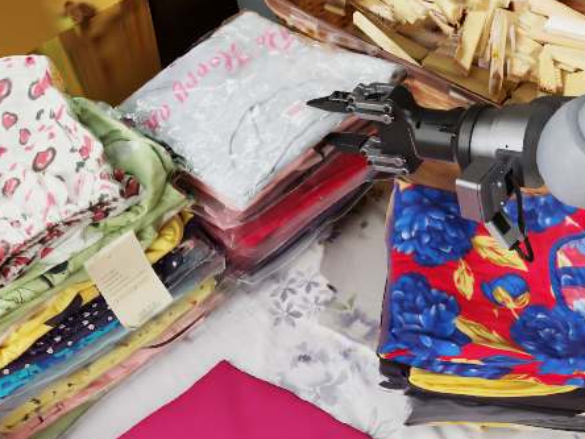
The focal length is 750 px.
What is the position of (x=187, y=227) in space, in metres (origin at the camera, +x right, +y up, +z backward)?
(-0.111, -0.008, -0.807)

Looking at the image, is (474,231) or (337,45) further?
(337,45)

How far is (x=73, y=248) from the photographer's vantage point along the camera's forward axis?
0.716 meters

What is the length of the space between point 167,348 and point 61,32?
0.724 m

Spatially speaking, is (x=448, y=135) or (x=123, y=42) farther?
(x=123, y=42)

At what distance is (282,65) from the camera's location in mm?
876

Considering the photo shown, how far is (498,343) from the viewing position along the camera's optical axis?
0.705m

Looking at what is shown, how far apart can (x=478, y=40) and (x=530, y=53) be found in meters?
0.073

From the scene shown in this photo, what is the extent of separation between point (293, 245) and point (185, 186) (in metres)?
0.156

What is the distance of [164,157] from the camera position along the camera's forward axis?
80.1 cm

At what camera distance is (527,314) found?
0.740 m

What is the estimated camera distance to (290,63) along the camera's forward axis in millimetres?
874

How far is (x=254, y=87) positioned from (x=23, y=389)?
0.399 metres

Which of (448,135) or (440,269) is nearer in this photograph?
(448,135)

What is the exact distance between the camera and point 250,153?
2.571 ft

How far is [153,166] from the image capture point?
780 mm

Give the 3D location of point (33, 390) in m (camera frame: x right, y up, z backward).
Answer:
(-0.265, -0.175, -0.793)

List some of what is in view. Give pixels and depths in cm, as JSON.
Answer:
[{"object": "grey packet", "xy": [237, 148], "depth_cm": 79.7}, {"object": "folded clothes", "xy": [310, 166], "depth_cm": 83.7}]
